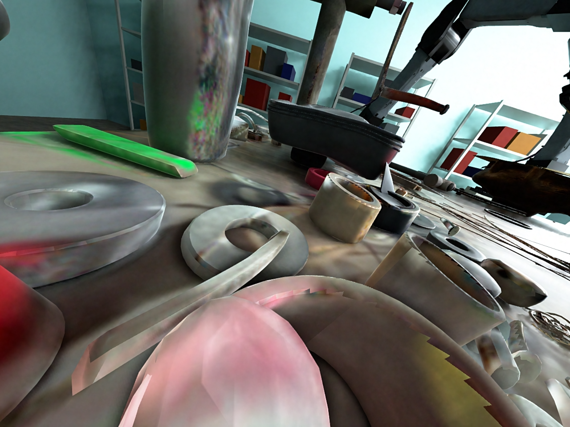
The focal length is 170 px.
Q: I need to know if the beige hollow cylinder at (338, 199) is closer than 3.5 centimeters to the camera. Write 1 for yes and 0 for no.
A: 0
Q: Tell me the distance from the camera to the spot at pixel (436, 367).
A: 2.8 centimeters.
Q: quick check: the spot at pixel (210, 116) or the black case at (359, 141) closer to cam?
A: The spot at pixel (210, 116).
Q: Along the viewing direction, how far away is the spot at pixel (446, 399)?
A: 2.6 centimeters.
